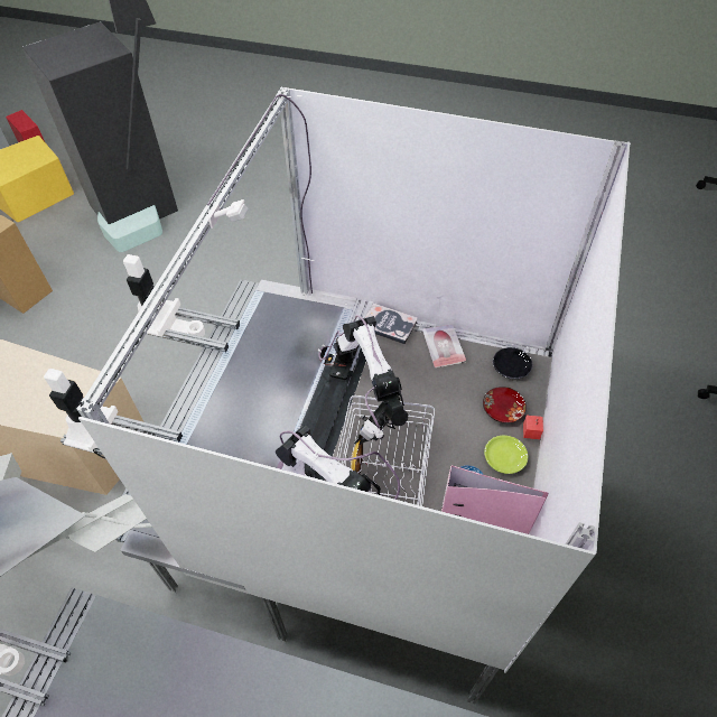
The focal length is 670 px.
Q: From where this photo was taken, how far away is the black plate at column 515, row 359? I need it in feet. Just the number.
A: 9
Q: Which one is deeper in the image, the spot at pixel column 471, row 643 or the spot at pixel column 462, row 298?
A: spot at pixel column 462, row 298
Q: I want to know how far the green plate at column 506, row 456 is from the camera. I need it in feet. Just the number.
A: 8
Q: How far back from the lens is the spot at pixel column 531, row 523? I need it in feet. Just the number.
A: 7
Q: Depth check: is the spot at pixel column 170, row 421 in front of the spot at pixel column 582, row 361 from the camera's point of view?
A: nope
